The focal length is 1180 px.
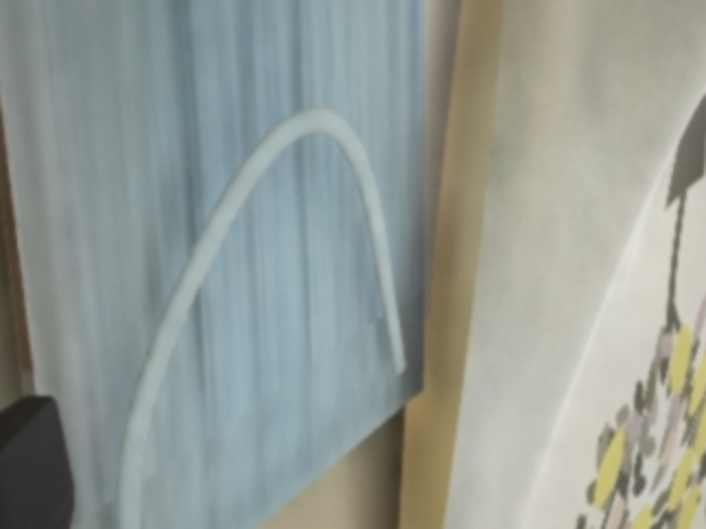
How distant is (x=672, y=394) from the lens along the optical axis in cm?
40.3

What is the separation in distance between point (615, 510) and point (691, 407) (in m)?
0.072

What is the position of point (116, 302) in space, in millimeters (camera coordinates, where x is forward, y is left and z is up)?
(150, 29, -5)

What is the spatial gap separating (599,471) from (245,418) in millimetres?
200

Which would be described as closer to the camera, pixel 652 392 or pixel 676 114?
pixel 676 114

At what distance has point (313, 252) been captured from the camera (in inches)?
7.42

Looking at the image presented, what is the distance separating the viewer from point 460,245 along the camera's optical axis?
217mm

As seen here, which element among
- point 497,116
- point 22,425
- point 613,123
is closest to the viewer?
point 22,425

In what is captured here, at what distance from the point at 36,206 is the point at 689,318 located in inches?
12.24

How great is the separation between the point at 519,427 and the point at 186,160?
12.2 centimetres

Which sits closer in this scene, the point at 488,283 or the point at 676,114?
the point at 488,283

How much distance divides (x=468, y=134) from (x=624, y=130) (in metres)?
0.051

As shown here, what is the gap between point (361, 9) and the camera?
0.188 meters

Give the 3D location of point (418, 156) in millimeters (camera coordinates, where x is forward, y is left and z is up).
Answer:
(213, -12, 19)

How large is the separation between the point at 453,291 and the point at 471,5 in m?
0.052

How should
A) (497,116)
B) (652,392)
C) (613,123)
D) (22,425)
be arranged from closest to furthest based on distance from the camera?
(22,425), (497,116), (613,123), (652,392)

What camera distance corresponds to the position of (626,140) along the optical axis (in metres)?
0.250

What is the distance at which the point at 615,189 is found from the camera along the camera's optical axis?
0.252 m

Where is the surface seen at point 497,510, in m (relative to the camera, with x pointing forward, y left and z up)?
(0.257, -0.032, -0.054)

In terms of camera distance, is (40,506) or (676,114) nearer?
(40,506)

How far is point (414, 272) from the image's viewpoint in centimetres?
22.0

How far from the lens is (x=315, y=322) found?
193mm

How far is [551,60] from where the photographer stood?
219 mm
